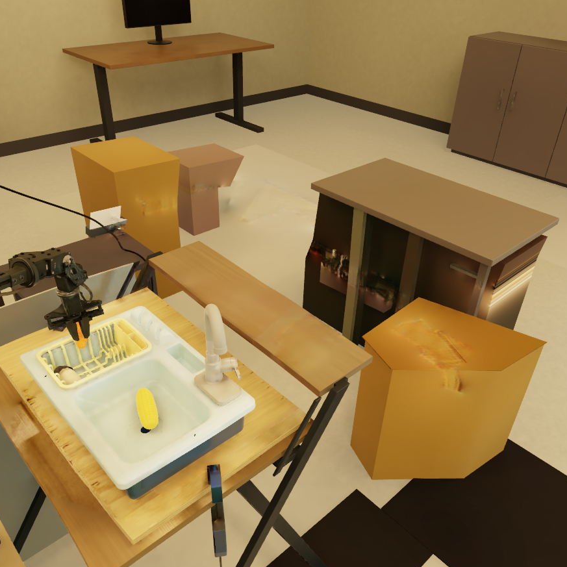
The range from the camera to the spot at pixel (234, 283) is 1.249 meters.
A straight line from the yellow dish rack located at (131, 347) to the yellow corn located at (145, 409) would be 0.159 meters long.
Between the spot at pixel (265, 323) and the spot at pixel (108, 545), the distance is 0.505 meters.
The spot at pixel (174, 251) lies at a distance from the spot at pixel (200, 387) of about 0.517 meters.
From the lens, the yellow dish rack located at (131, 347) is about 1.054 meters away.
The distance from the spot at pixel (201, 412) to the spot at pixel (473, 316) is 1.099 meters.
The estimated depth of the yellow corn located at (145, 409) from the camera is 0.939 meters.
